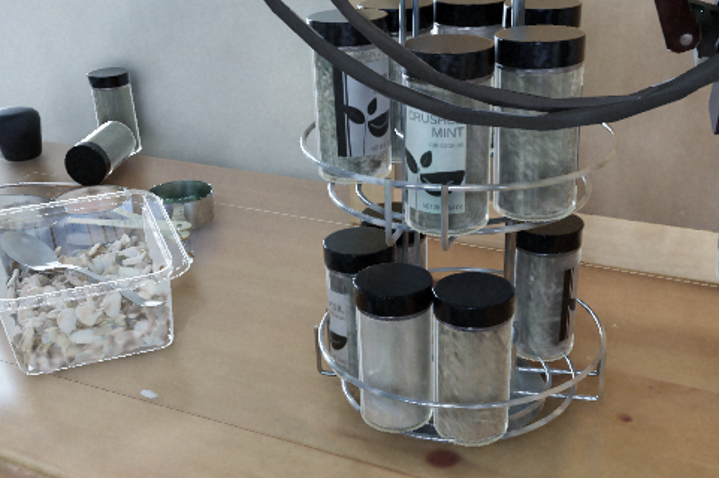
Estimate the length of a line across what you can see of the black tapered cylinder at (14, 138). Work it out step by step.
True size ≈ 6.0 cm
Edge pixels: (14, 106), (14, 160)
Size in the image = 160 − 106 = 54 px
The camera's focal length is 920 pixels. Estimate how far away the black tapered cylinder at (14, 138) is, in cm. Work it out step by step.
Depth = focal length × true size / size in the image = 920 × 6.0 / 54 = 102.2 cm
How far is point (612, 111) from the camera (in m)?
0.243
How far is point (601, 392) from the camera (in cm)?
56.3
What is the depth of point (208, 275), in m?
0.767
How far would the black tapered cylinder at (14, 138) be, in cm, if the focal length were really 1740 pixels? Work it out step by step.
Depth = focal length × true size / size in the image = 1740 × 6.0 / 54 = 193.3 cm
